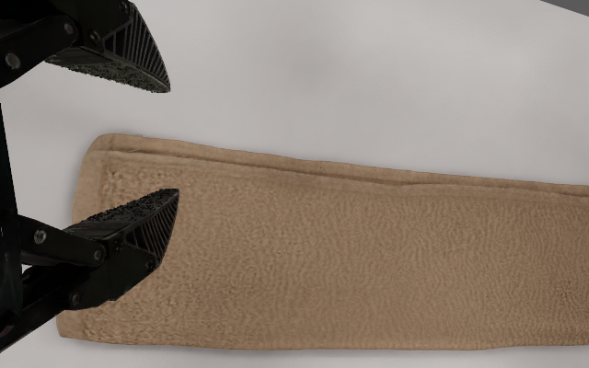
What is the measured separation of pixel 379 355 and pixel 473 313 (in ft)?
0.330

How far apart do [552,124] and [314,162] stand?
28.4cm

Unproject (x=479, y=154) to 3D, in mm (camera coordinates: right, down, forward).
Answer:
(197, -32, 352)

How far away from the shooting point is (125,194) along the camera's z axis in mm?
273

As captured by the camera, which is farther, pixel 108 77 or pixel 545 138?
pixel 545 138

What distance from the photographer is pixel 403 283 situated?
12.29 inches

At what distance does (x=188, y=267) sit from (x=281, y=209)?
0.092 metres

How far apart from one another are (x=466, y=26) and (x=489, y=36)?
30 millimetres

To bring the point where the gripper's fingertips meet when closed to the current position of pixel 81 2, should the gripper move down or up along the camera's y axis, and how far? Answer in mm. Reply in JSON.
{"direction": "up", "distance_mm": 35}

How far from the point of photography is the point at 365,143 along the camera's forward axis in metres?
0.328

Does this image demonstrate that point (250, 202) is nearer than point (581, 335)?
Yes

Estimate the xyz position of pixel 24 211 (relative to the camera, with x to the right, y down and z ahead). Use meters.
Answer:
(-0.217, 0.022, 0.265)

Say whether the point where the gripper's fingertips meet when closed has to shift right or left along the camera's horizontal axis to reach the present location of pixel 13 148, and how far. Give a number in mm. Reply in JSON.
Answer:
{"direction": "left", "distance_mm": 154}

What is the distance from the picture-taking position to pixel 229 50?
311 millimetres

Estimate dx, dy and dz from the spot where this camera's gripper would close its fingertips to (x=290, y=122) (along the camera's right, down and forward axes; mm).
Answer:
(70, -33, 116)

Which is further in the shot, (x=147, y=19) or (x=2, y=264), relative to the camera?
(x=147, y=19)

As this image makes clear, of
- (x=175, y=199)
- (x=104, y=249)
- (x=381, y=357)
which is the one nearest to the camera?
(x=104, y=249)

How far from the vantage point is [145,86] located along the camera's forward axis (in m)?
0.174

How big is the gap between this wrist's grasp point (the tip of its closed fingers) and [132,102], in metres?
0.122

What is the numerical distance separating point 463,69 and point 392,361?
12.14 inches

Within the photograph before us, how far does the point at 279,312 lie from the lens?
11.13 inches

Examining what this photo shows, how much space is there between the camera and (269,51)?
0.318m

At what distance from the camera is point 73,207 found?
0.258m

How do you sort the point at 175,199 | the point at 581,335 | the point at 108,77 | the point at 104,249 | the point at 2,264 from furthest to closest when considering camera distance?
the point at 581,335
the point at 175,199
the point at 108,77
the point at 104,249
the point at 2,264

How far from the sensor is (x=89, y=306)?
0.367 ft

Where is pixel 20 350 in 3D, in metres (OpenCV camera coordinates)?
(-0.211, 0.129, 0.255)

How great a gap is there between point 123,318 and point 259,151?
0.175 meters
